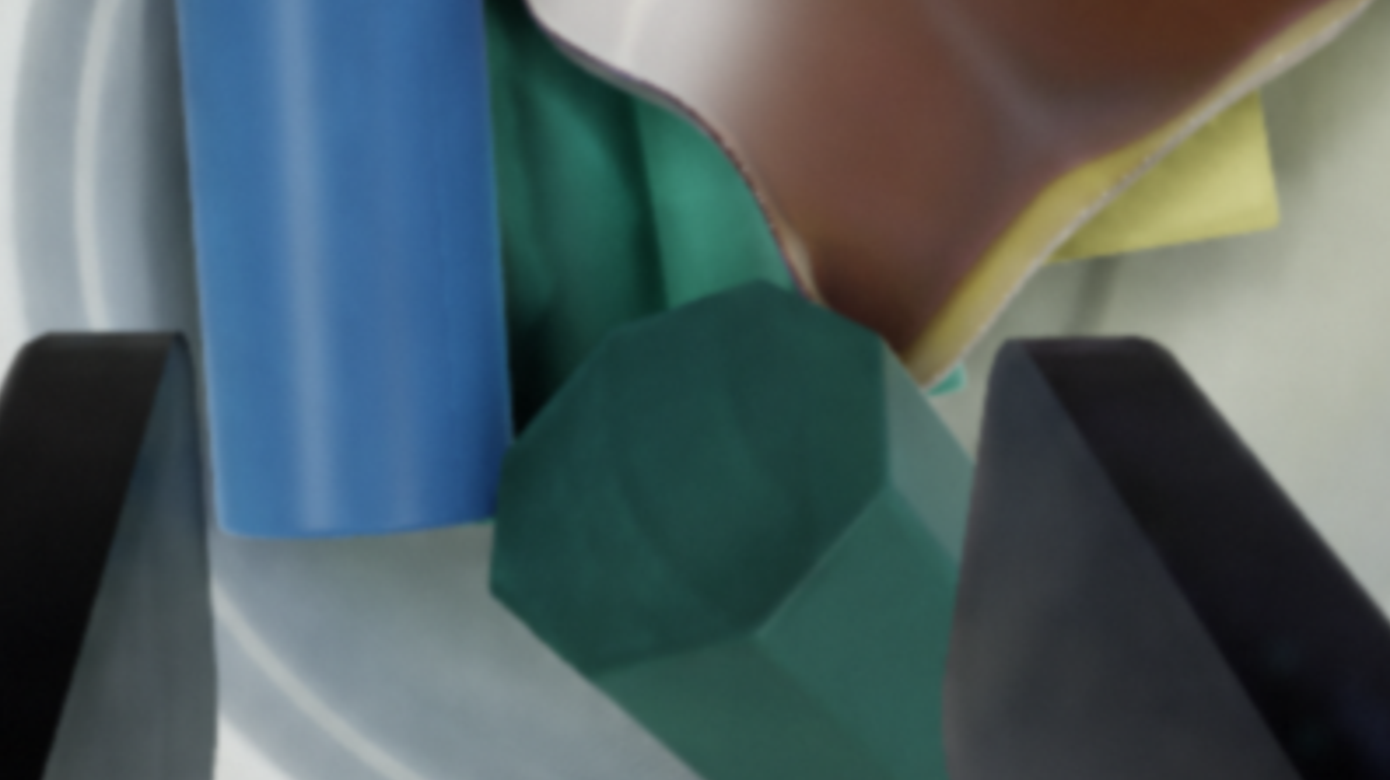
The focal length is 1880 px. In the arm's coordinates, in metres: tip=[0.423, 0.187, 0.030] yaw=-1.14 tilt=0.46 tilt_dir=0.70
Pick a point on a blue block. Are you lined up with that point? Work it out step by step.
Blue block: pixel (278, 138)
Going straight down, the gripper lands at: (629, 440)
Error right in the picture ≈ -0.031 m
Error up in the picture ≈ 0.026 m
Picture right, in the arm's axes = (cos(yaw), sin(yaw)) = (cos(-1.14), sin(-1.14)) = (0.418, -0.909)
Picture up, in the arm's axes = (-sin(yaw), cos(yaw)) = (0.909, 0.418)
Move = error right · picture right + error up · picture up = -0.031 · (0.418, -0.909) + 0.026 · (0.909, 0.418) = (0.011, 0.039) m
New position = tip + move = (0.423, 0.187) + (0.011, 0.039) = (0.434, 0.226) m
Length of the move = √(0.011² + 0.039²) = 0.041 m
Lined up (within 0.02 m)? 0.041 ≥ 0.02, so no
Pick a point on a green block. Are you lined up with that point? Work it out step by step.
Green block: pixel (754, 463)
Going straight down, the gripper lands at: (629, 440)
Error right in the picture ≈ 0.011 m
Error up in the picture ≈ -0.002 m
Picture right, in the arm's axes = (cos(yaw), sin(yaw)) = (cos(-1.14), sin(-1.14)) = (0.418, -0.909)
Picture up, in the arm's axes = (-sin(yaw), cos(yaw)) = (0.909, 0.418)
Move = error right · picture right + error up · picture up = 0.011 · (0.418, -0.909) + (-0.002) · (0.909, 0.418) = (0.003, -0.011) m
New position = tip + move = (0.423, 0.187) + (0.003, -0.011) = (0.426, 0.176) m
Length of the move = √(0.003² + (-0.011)²) = 0.011 m
Lined up (within 0.02 m)? 0.011 < 0.02, so yes
